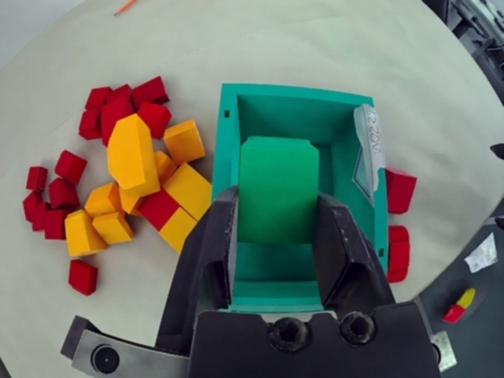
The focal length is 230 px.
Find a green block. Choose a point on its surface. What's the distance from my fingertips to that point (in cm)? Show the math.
Where the fingertips would meet: at (274, 188), depth ≈ 10.6 cm
Green block: at (278, 165), depth ≈ 8.9 cm
Forward = object depth − fingertip depth = 8.9 − 10.6 = -1.7 cm
Right of the fingertips ≈ 0.0 cm
Down from the fingertips ≈ -0.9 cm
Total distance = √(forward² + right² + down²) = √((-1.7)² + 0.0² + (-0.9)²) = 1.9 cm
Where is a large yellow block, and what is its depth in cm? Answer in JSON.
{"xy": [133, 146], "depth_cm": 16.3}
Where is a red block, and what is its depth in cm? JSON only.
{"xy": [78, 277], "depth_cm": 18.5}
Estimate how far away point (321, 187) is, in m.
0.222
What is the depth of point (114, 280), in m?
0.201
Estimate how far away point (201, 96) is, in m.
0.242
